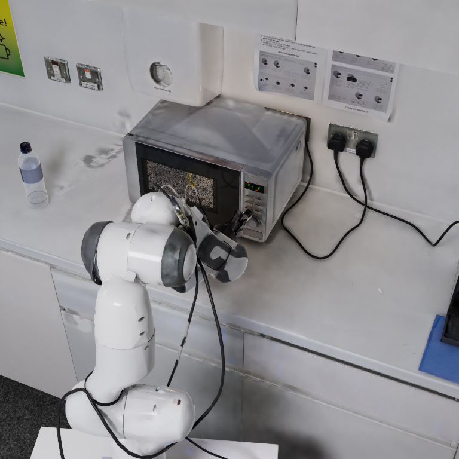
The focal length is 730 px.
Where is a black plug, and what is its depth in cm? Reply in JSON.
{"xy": [363, 151], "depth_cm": 207.7}
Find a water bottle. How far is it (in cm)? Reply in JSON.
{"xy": [36, 181], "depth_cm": 211.3}
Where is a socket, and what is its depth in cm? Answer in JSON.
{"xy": [339, 130], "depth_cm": 209.1}
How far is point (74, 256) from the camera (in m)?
2.042
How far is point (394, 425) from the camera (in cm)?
195.0
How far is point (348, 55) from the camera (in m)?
1.929
